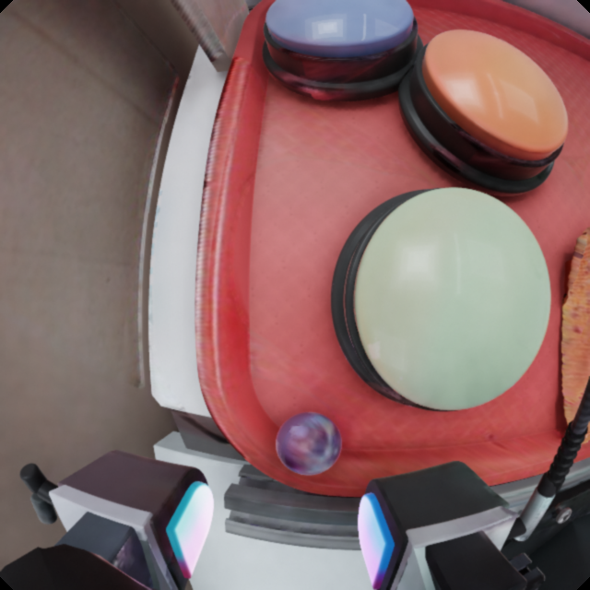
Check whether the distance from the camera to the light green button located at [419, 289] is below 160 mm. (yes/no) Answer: Yes.
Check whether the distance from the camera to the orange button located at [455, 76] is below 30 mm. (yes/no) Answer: No.
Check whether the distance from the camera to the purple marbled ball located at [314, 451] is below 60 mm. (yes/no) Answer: No.
